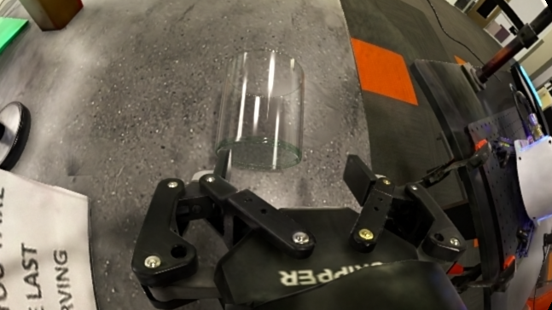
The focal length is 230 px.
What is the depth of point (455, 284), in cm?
23.6
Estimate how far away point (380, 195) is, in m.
0.097
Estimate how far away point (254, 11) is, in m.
0.321
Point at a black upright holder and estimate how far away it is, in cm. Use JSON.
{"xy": [14, 140], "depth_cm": 18.5}
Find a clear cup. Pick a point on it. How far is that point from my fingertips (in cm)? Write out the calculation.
Where the fingertips would meet: pixel (287, 155), depth ≈ 17.1 cm
Clear cup: pixel (273, 83), depth ≈ 17.5 cm
Forward = object depth - fingertip depth = 17.5 - 17.1 = 0.4 cm
Right of the fingertips ≈ -1.0 cm
Down from the fingertips ≈ -5.8 cm
Distance = √(forward² + right² + down²) = √(0.4² + (-1.0)² + (-5.8)²) = 5.9 cm
